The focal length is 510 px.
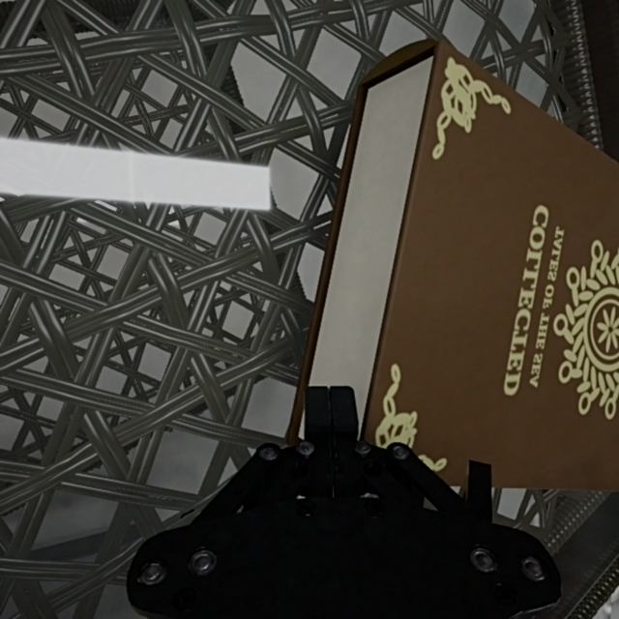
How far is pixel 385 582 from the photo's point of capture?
0.10 m

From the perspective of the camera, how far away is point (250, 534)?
11.3 centimetres

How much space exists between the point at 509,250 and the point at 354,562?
13.2cm

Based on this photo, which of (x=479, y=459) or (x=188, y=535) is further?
(x=479, y=459)

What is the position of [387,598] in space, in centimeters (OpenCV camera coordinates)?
(1.6, 5.8, 10.1)

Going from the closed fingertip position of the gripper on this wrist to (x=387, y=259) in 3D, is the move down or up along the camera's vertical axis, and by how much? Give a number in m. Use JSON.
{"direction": "up", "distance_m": 0.048}

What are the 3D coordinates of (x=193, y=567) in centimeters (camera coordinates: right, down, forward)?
(-2.4, 5.4, 10.7)

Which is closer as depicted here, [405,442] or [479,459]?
[405,442]

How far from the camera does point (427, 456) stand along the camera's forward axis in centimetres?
17.5

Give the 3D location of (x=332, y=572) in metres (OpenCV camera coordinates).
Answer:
(0.005, 0.055, 0.105)

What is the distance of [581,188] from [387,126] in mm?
92

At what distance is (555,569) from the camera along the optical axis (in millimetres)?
107

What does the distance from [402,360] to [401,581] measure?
2.95 inches

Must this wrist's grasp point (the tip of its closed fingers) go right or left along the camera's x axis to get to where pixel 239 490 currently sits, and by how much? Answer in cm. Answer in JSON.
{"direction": "left", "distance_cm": 2.4}

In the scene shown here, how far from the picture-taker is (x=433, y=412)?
175mm

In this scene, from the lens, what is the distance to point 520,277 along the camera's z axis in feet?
0.65

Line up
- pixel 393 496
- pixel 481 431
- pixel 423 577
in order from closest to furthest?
pixel 423 577
pixel 393 496
pixel 481 431

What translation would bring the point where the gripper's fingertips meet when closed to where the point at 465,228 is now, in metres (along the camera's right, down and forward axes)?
(0.049, -0.060, 0.009)

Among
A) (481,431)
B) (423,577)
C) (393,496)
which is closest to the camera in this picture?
(423,577)

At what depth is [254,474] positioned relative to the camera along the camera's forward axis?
0.13m

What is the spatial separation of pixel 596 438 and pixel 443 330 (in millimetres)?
114

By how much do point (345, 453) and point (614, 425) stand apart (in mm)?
166

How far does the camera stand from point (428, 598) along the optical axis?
0.331ft

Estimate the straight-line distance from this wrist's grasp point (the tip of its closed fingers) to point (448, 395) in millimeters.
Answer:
44

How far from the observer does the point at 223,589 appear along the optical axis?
10.2 centimetres

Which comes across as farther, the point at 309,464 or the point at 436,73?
the point at 436,73
